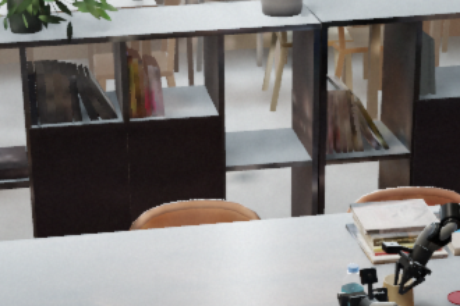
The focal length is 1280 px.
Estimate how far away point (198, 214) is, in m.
4.317
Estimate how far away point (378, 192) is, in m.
4.359
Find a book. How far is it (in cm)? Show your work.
Location: (418, 210)
Edge pixels: (355, 219), (433, 214)
Apparent span = √((433 − 355)² + (219 − 214)²) = 78 px
Real span ≈ 24.9 cm
Distance from the camera = focal length × real span ÷ apparent span = 1280 × 24.9 ÷ 78 = 408.6 cm
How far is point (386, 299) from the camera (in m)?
3.464
